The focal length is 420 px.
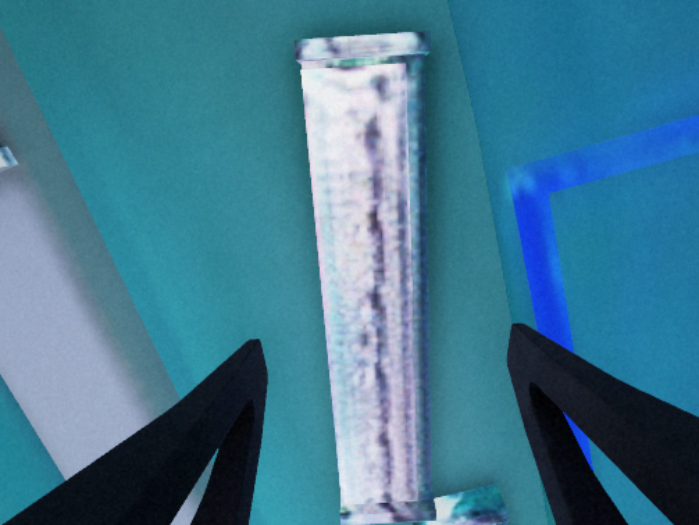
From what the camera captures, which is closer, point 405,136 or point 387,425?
point 405,136

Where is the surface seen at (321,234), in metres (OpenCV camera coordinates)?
(-0.009, -0.010, 0.140)

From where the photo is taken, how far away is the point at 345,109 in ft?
0.414

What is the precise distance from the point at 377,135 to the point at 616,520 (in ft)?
0.361

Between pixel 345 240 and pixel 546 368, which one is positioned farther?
pixel 345 240

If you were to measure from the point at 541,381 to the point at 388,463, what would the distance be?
0.100 meters

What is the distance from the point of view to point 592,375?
0.078 meters

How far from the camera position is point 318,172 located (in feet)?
0.437

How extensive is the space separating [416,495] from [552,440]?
102mm

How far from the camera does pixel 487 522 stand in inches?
7.06

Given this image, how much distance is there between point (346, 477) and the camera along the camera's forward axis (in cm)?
17.6

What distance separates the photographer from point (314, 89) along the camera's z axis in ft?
0.408

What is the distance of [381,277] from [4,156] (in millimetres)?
117

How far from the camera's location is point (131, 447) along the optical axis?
0.068 m

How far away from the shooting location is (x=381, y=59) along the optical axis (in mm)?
123

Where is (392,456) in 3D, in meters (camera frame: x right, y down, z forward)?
(0.018, 0.076, 0.172)

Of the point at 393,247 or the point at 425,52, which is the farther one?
the point at 393,247
